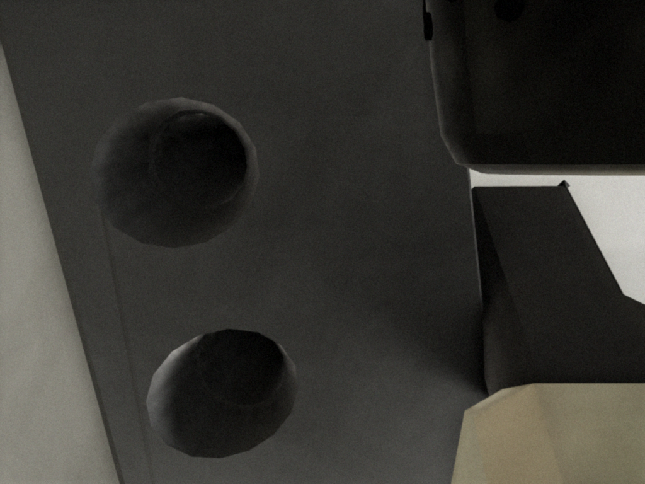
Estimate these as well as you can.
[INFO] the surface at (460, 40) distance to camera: 1 in.
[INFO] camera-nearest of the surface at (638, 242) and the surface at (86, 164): The surface at (86, 164).
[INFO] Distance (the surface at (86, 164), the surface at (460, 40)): 2 in.
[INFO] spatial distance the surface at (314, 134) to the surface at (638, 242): 3 in.
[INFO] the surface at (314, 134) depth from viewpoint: 3 in.
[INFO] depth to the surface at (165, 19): 3 in.
